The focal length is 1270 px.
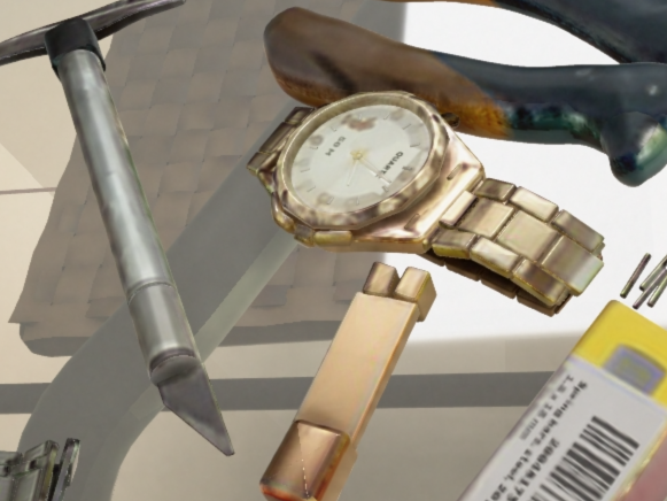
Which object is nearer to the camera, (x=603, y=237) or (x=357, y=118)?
(x=603, y=237)

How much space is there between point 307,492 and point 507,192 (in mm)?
84

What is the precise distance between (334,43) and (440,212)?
2.49 inches

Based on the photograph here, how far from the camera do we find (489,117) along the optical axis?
0.312 metres

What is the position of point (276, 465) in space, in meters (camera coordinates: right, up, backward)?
(-0.012, -0.046, -0.269)

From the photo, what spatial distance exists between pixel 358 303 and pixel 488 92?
0.062 m

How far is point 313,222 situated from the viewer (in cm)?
29.9

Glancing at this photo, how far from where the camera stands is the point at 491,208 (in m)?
0.292

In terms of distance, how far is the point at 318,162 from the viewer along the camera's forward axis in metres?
0.313

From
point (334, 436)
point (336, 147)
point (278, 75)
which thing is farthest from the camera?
point (278, 75)

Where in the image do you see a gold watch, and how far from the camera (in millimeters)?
(393, 166), 304 millimeters

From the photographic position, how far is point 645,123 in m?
0.288

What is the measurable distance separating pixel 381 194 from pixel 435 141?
1.8 centimetres

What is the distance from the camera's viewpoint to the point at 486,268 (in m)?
0.297

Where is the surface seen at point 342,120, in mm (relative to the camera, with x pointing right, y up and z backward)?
(2, 33, -320)

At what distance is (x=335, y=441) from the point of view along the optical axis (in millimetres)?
269

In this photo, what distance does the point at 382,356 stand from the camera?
0.283 meters

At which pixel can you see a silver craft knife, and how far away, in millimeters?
(87, 109), 352 millimeters

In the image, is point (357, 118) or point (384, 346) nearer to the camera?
point (384, 346)
